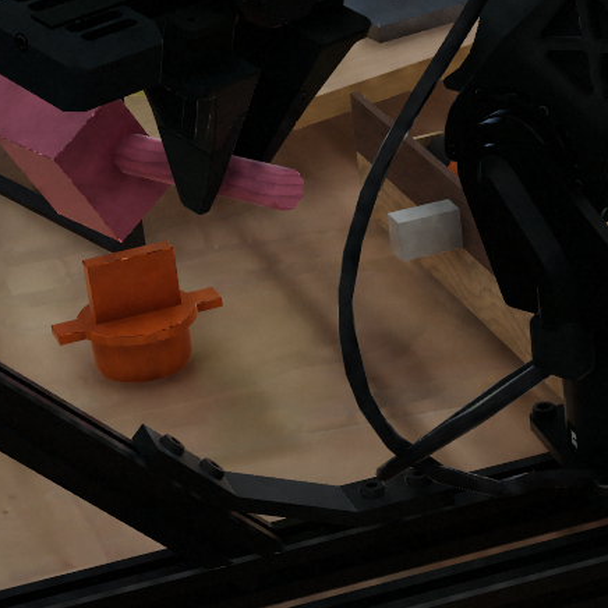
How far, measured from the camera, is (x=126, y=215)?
1012 mm

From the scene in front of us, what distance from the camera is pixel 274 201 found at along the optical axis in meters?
0.945

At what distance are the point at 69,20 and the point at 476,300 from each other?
0.242 meters

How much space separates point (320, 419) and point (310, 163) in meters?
0.259

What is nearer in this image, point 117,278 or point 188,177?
point 188,177

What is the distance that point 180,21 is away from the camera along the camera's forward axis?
89.8 centimetres

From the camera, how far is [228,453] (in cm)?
98.5

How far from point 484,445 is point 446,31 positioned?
33.4 cm

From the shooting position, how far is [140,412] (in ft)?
3.362

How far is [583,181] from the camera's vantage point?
814 millimetres

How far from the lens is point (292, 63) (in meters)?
0.946

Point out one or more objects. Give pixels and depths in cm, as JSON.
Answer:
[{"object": "cap", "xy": [142, 327], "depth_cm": 104.0}]

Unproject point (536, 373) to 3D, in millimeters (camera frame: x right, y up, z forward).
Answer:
(70, -21, 837)

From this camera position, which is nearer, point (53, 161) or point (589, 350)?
point (589, 350)

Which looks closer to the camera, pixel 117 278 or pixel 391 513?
pixel 391 513

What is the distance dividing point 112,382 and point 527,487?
0.806 ft

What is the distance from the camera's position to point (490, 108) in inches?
32.62

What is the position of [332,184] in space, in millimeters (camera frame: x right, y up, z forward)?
(13, 52, 1212)
